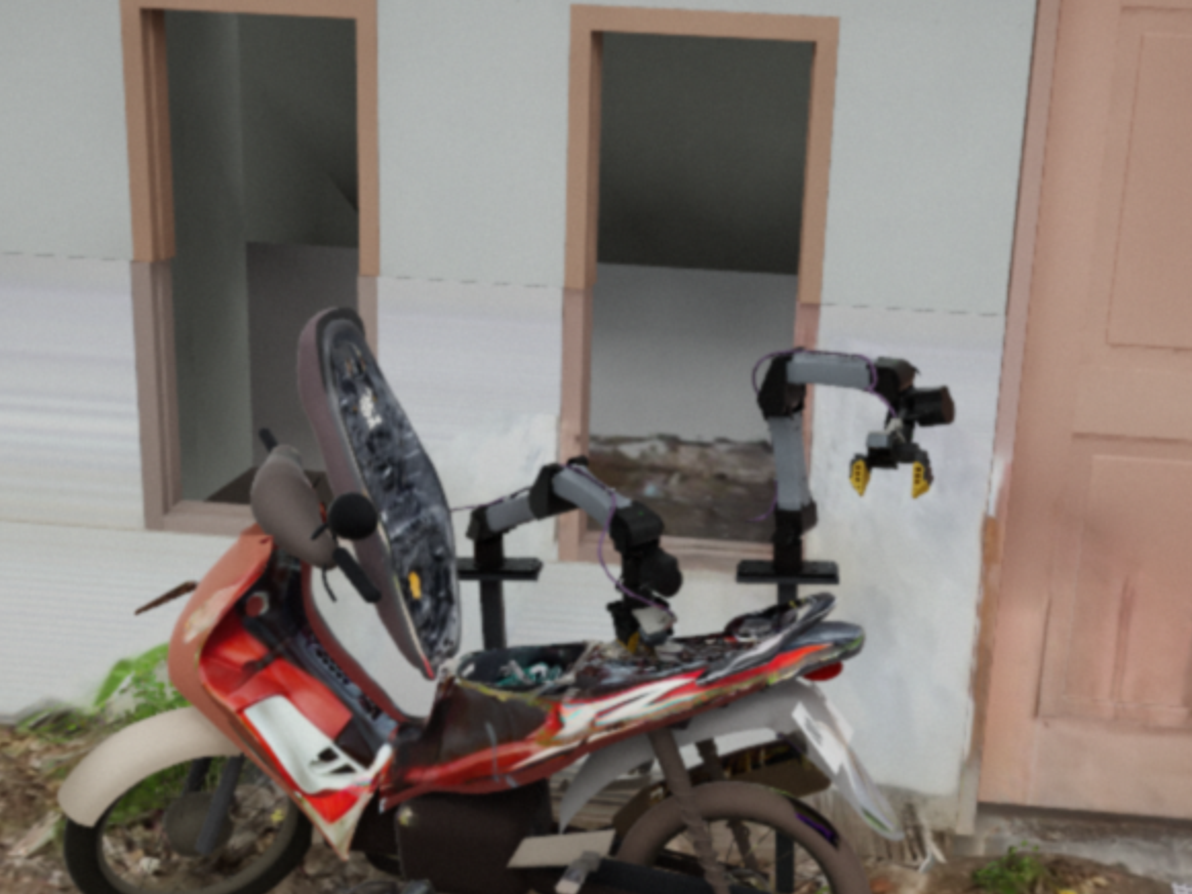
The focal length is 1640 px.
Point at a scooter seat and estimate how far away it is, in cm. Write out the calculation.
Location: (345, 411)
Opposite edges: (323, 311), (448, 658)
Apparent size = √((448 − 323)² + (658 − 311)²) = 369 px
Real size ≈ 69.8 cm
Distance from the camera = focal length × real size / apparent size = 1640 × 69.8 / 369 = 310.2 cm
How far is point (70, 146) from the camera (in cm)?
352.5
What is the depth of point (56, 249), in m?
3.59
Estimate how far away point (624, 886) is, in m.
3.08
